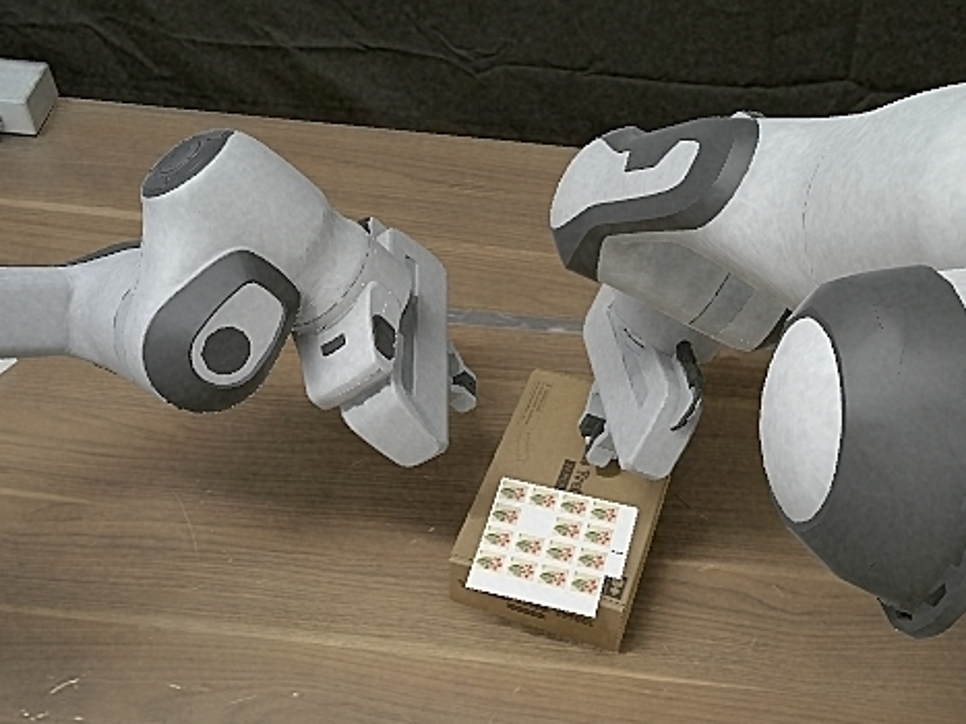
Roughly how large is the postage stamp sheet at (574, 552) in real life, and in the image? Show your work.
True size ≈ 11.2 cm
Edges: (484, 531), (624, 564)
Size in the image = √((624 - 484)² + (564 - 531)²) = 144 px
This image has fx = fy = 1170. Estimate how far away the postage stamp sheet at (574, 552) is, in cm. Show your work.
Distance = focal length × true size / size in the image = 1170 × 11.2 / 144 = 91.0 cm
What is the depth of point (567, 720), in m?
0.900
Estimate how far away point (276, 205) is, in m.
0.753
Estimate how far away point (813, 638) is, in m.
0.955
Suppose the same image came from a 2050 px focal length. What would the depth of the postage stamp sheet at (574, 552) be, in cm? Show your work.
Distance = focal length × true size / size in the image = 2050 × 11.2 / 144 = 159.4 cm
